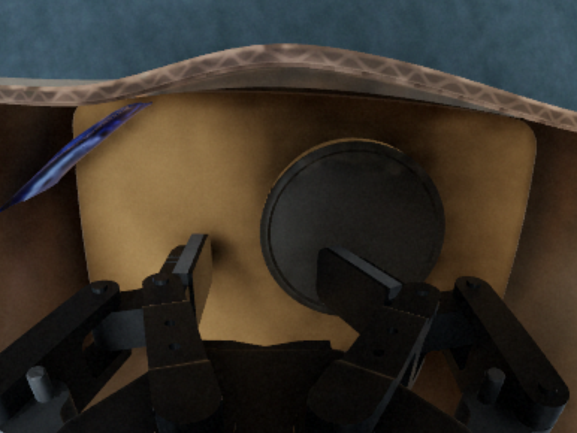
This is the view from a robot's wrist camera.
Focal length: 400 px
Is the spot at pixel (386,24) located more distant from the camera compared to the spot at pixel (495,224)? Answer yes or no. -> yes
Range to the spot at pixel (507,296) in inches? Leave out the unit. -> 7.3
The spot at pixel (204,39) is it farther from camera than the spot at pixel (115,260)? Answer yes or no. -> yes
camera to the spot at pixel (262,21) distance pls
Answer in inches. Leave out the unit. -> 7.7
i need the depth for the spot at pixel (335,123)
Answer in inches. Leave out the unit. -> 5.8
